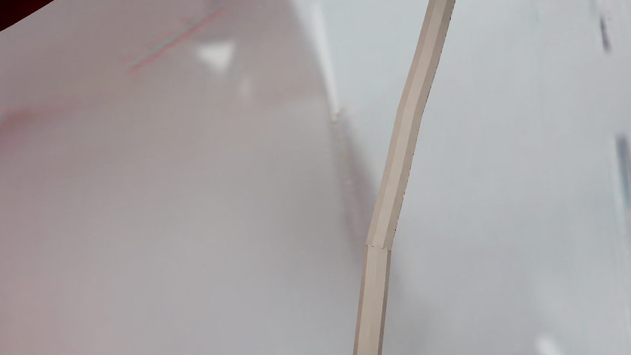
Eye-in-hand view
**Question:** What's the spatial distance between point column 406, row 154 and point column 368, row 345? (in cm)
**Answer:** Approximately 4.8 cm

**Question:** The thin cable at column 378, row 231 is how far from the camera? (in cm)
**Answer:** Approximately 21.7 cm

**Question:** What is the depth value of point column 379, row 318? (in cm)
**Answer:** Approximately 21.1 cm

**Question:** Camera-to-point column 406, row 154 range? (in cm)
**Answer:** Approximately 22.0 cm

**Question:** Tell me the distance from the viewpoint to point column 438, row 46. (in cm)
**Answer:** Approximately 22.3 cm

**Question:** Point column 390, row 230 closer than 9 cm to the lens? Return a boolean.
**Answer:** False

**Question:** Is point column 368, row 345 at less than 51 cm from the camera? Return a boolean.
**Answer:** True

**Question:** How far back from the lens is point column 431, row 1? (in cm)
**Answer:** Approximately 22.4 cm

